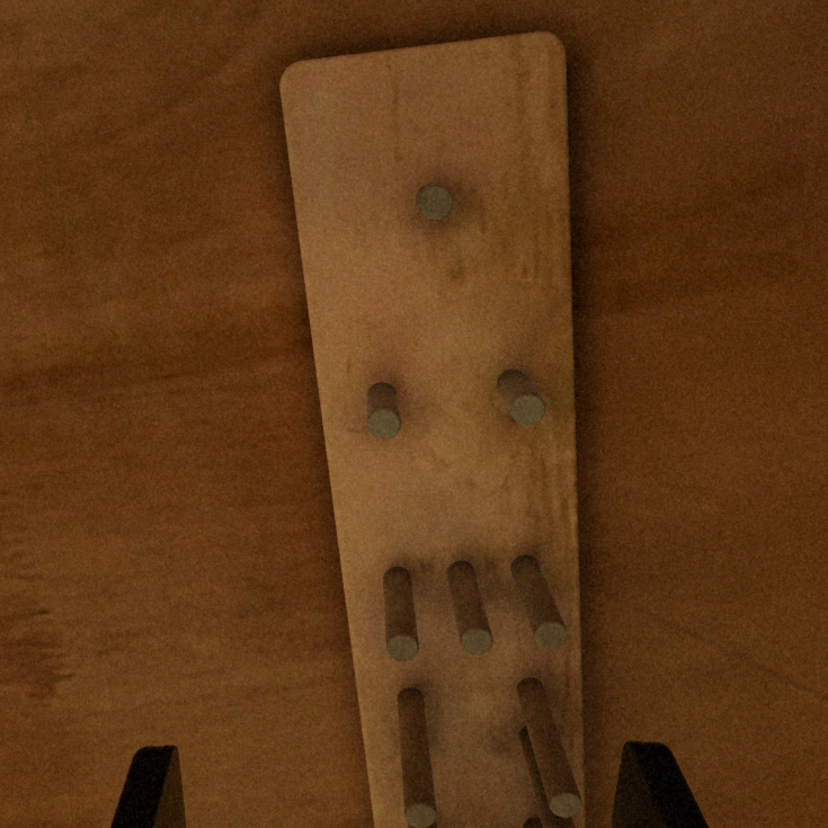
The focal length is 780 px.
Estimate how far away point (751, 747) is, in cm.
19.9
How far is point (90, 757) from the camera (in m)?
0.203
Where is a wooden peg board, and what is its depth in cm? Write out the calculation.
Location: (426, 260)
Edge pixels: (324, 436), (575, 429)
Apparent span = √((575 − 324)² + (436 − 429)²) = 251 px
Actual span ≈ 5.2 cm
Depth = focal length × actual span / apparent span = 780 × 5.2 / 251 = 16.2 cm
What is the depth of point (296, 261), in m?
0.163
